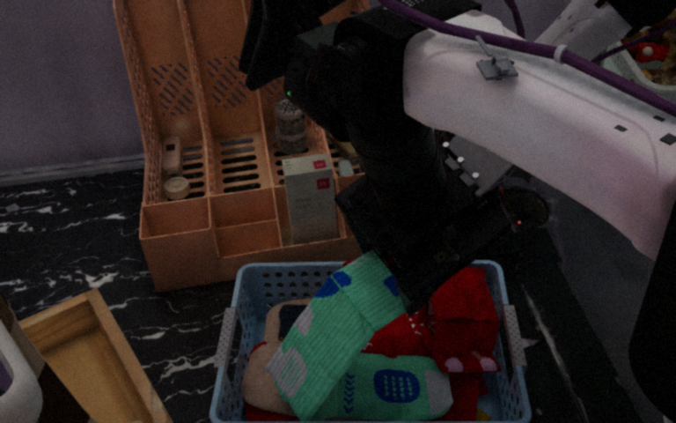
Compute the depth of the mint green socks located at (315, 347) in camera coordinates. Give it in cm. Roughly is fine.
Approx. 66 cm.
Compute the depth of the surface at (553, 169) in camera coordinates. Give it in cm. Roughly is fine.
Approx. 37 cm.
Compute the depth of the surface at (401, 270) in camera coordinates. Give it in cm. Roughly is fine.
Approx. 57 cm.
